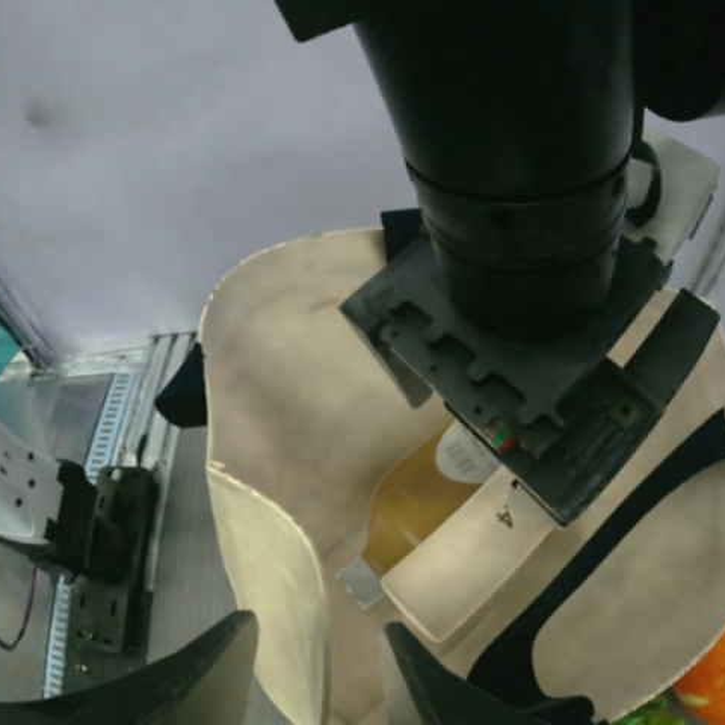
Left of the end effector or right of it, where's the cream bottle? Right
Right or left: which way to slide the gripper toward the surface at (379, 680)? Right
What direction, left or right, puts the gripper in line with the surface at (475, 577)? Right
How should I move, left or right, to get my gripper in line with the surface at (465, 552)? Right
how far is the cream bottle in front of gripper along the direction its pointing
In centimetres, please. 8.7 cm
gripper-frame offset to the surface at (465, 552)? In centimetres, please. Right by 7.9 cm / down by 9.4 cm / forward by 9.9 cm
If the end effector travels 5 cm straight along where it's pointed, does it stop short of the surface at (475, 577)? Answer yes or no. Yes
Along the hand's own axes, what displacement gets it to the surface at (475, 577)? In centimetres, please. Right by 8.4 cm / down by 10.4 cm / forward by 8.5 cm
